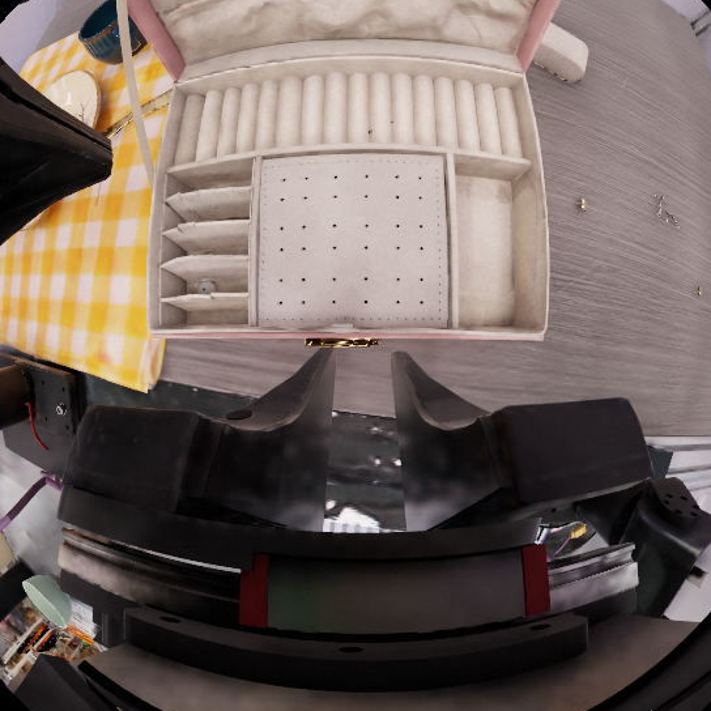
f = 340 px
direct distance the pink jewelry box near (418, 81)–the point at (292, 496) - 22.5 cm
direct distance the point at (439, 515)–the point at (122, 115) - 41.2 cm
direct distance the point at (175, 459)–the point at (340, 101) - 20.8 cm
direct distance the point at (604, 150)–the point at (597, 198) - 5.6 cm
